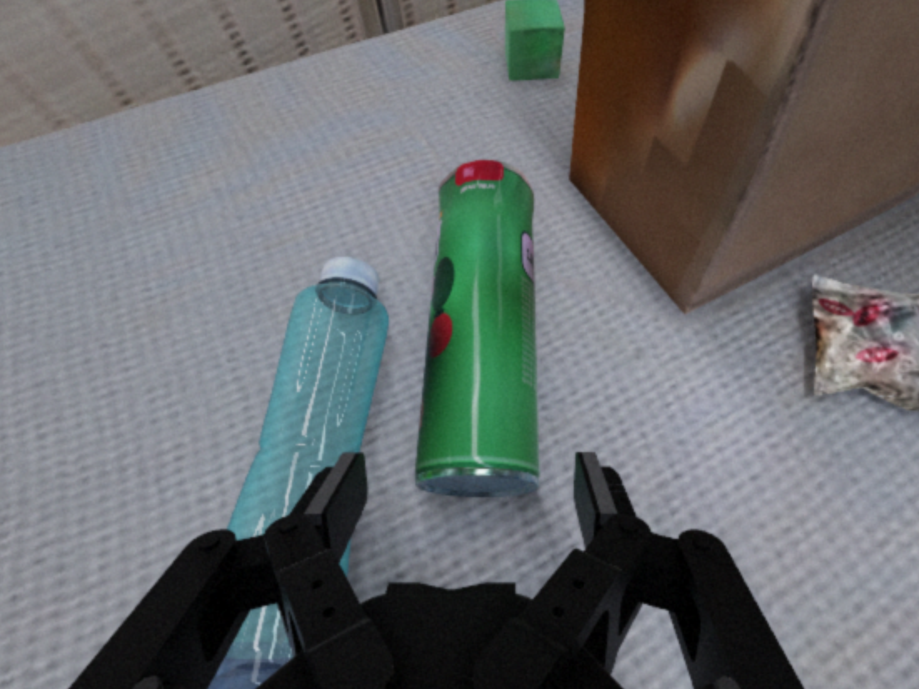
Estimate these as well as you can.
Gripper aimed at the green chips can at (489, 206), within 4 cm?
no

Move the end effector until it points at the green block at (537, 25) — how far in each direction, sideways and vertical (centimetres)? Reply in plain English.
4 cm to the right and 25 cm up, then it's aligned.

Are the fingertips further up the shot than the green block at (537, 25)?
No.

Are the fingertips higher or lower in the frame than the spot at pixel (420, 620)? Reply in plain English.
In the frame, the fingertips appear higher than the spot at pixel (420, 620).

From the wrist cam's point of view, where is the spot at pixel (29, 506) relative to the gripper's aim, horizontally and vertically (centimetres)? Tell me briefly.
Approximately 27 cm to the left and 8 cm down.

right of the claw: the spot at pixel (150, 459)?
no

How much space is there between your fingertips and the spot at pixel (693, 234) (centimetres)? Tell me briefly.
approx 21 cm

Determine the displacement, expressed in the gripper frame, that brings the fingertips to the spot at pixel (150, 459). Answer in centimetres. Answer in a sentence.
Move 21 cm to the left, 6 cm down and 10 cm forward.

